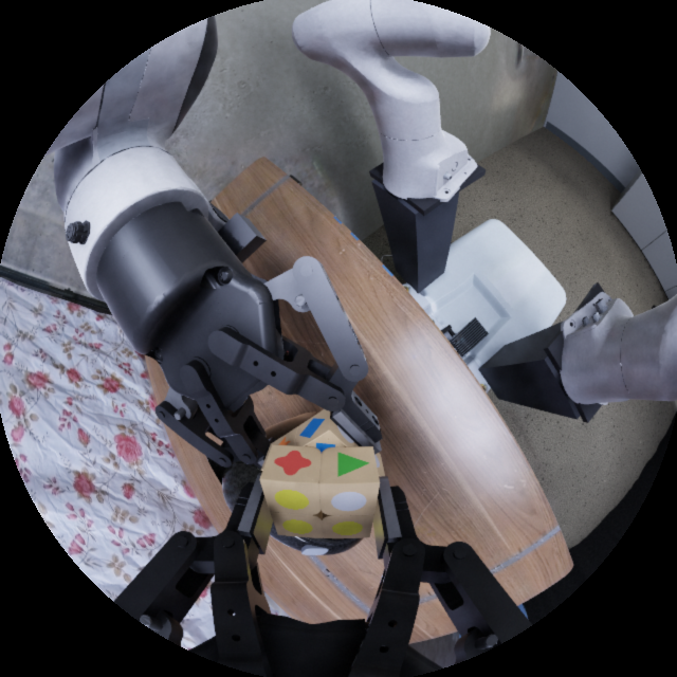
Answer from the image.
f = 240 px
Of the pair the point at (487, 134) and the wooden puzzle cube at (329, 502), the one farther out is the point at (487, 134).
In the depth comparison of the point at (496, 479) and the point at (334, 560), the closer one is the point at (496, 479).
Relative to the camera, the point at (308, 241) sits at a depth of forty-seven centimetres.
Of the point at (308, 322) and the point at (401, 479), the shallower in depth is the point at (401, 479).
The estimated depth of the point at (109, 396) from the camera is forty-four centimetres.
